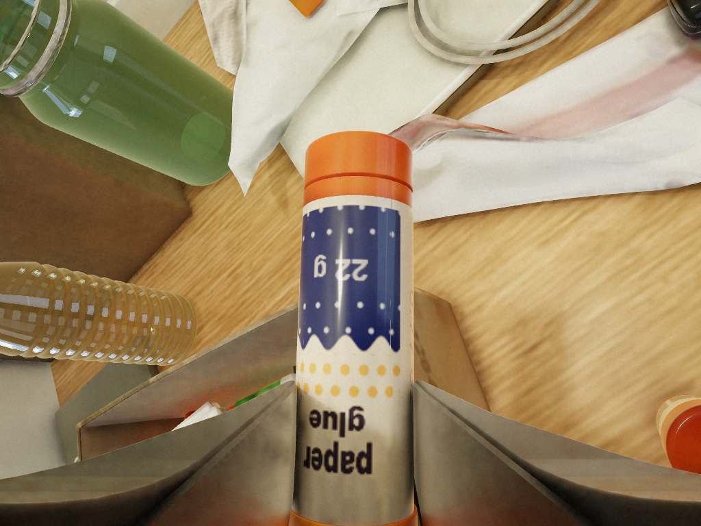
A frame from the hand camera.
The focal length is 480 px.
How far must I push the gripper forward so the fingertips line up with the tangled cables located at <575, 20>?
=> 0.23 m
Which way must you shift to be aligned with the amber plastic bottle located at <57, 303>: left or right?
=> left
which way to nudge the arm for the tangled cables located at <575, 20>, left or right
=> right
